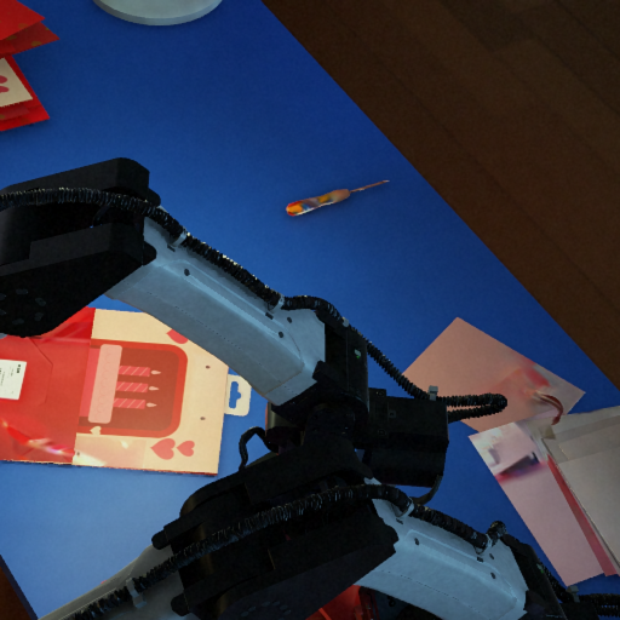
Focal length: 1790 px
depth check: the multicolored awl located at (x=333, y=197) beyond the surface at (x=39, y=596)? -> yep
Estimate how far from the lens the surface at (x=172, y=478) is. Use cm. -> It's 162 centimetres away.
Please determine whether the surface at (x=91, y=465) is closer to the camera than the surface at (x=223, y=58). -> yep
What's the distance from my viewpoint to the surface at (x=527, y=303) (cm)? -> It's 181 centimetres away.
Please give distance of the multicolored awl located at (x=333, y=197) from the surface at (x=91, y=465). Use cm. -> Just about 42 centimetres.
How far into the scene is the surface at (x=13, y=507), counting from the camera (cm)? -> About 159 centimetres.
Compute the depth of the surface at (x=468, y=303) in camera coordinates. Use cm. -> It's roughly 180 centimetres from the lens.
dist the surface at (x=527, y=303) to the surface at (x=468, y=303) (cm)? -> Just about 6 centimetres.
